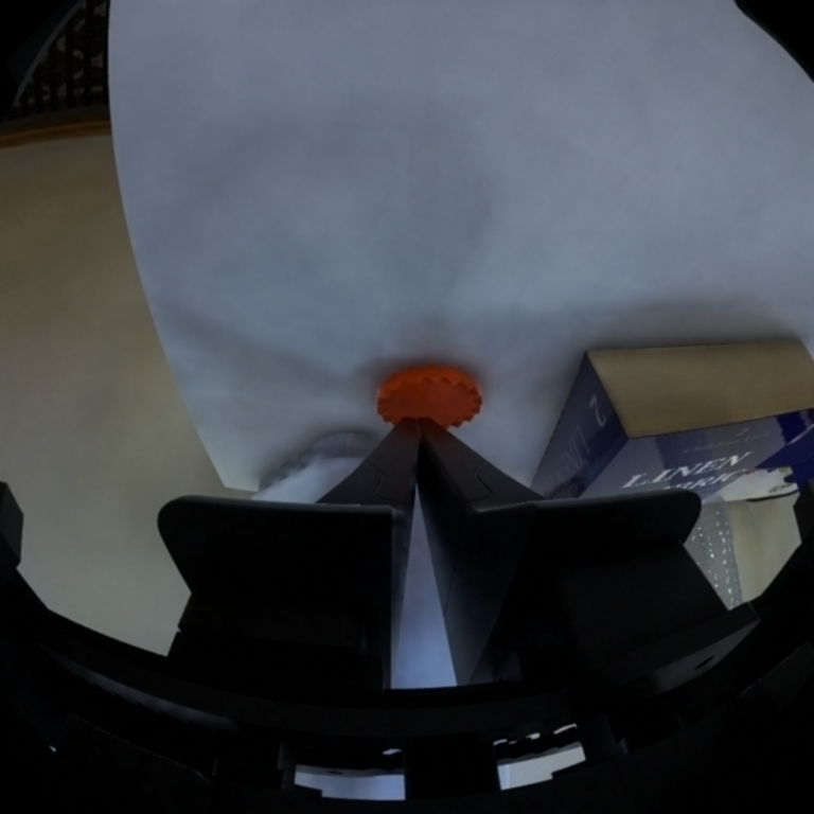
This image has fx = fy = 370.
1. what's the side-to-side gap from the fingers to the surface at (247, 467)
Measure in m. A rough figure will do.
0.08 m to the left
2. From the jaws, how far left or right is the surface at (216, 417) in m? A rough figure will do.
0.07 m to the left
3. For the tool to point directly at the surface at (247, 467), does it move up or down in the camera picture?
down
4. If I want the fingers aimed exactly at the surface at (25, 464), how do I shift them without going forward in m? A rough figure will do.
0.30 m to the left, then 0.06 m down
